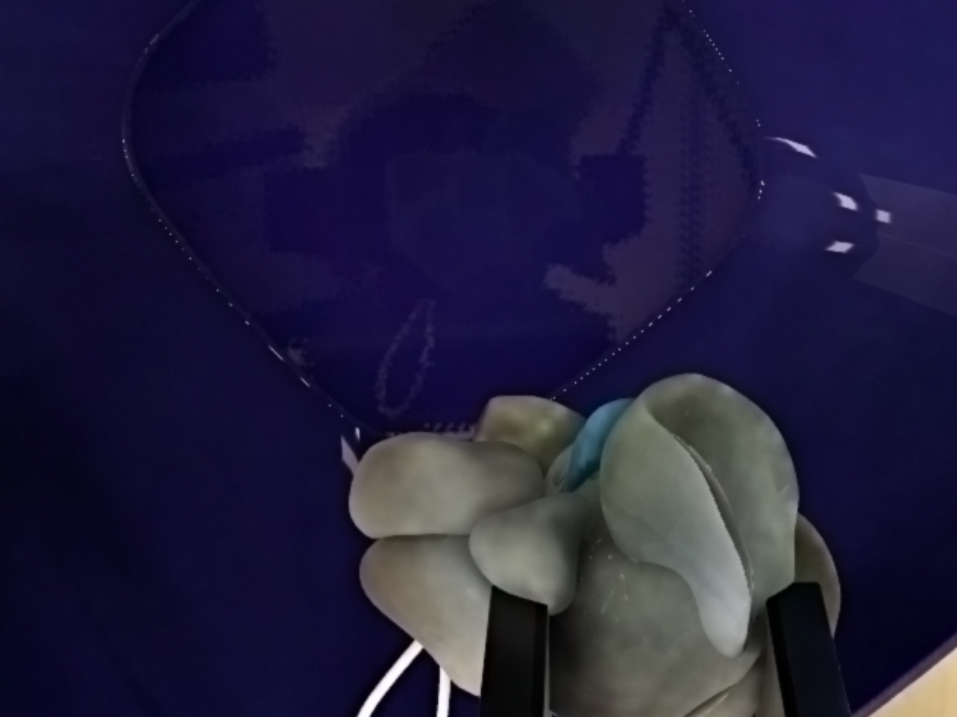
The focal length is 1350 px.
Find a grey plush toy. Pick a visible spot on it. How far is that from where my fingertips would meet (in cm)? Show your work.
Where the fingertips would meet: at (654, 650), depth: about 16.3 cm
Grey plush toy: at (631, 567), depth: about 15.3 cm
Ahead = object depth - fingertip depth = 15.3 - 16.3 = -1.0 cm
Right of the fingertips: about -0.3 cm
Down from the fingertips: about -1.2 cm
Distance = sqrt(ahead^2 + right^2 + down^2) = sqrt((-1.0)^2 + (-0.3)^2 + (-1.2)^2) = 1.6 cm
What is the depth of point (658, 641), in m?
0.153
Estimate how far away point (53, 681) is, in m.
0.206
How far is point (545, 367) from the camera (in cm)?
27.4
